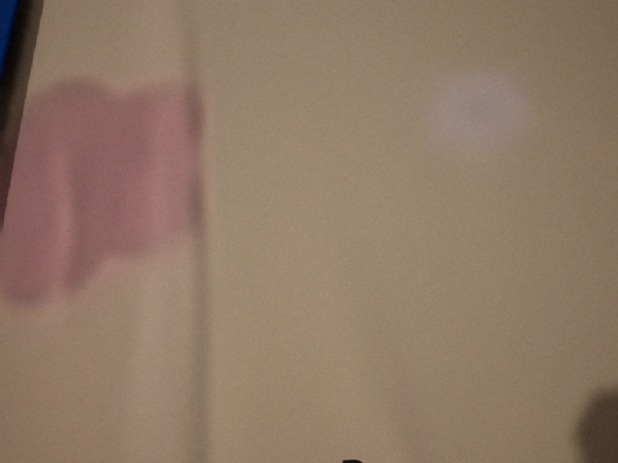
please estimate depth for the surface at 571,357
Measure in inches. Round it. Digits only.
9

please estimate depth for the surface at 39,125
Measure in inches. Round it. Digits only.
11

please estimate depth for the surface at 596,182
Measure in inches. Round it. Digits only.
10

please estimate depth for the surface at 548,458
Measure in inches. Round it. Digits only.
8

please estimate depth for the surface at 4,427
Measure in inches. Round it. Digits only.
9

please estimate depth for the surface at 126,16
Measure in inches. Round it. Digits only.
12

